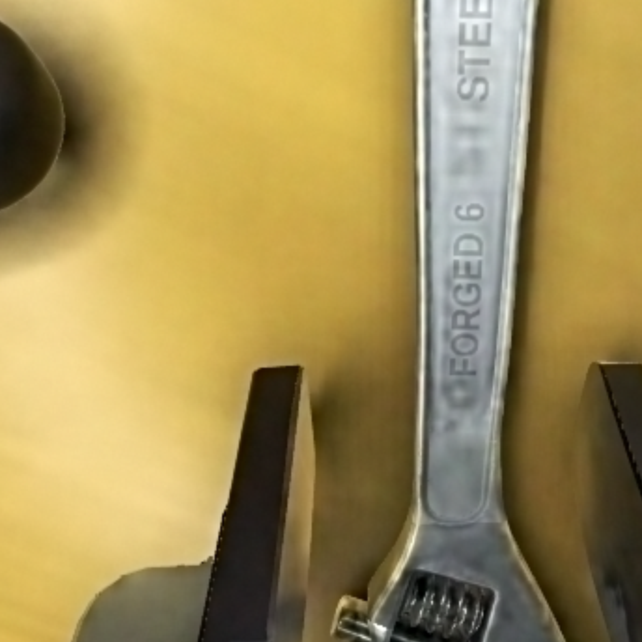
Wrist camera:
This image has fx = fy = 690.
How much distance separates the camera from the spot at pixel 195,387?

Somewhere near 4.3 inches.

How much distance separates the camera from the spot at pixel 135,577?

Somewhere near 2.7 inches.

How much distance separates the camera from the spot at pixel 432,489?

Somewhere near 3.9 inches.

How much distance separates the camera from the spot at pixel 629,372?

Somewhere near 3.2 inches.

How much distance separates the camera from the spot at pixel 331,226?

Somewhere near 4.0 inches.

